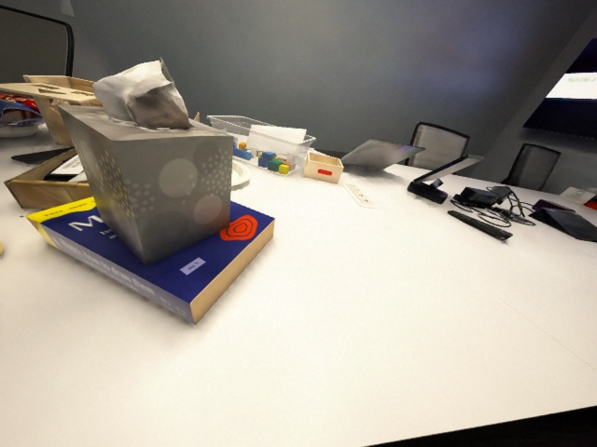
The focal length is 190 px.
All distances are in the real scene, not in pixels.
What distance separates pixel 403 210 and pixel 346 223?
27.0 centimetres

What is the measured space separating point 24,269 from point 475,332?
59.2cm

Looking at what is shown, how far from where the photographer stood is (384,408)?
0.182 m

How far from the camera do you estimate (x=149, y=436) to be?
139 millimetres

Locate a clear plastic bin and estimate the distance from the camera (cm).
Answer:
[265, 150], 60.1 cm

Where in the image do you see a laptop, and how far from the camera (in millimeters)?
(366, 156), 839 millimeters

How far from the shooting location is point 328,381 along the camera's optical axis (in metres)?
0.190

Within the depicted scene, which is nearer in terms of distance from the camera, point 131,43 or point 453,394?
point 453,394

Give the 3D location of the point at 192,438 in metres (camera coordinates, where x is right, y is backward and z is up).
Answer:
(-0.081, -0.142, -0.164)

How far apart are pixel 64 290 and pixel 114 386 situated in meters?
0.132

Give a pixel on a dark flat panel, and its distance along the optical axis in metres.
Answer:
(548,216), 0.838 metres

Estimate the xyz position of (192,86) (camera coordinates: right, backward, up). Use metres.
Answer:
(-0.969, -1.704, 1.259)

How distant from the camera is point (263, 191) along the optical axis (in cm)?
50.9

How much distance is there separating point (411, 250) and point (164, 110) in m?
0.490

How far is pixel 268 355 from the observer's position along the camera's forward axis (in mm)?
197

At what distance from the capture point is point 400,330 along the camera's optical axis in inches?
10.01

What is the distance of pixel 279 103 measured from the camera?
1885mm

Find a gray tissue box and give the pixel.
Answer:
(145, 208)

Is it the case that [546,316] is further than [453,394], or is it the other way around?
[546,316]

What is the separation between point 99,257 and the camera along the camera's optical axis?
20.4cm

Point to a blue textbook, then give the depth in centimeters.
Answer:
(205, 282), 20.0 centimeters

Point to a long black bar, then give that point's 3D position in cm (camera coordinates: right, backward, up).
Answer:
(497,234), at (60.9, -56.9, -3.3)

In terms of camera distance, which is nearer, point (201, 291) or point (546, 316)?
point (201, 291)
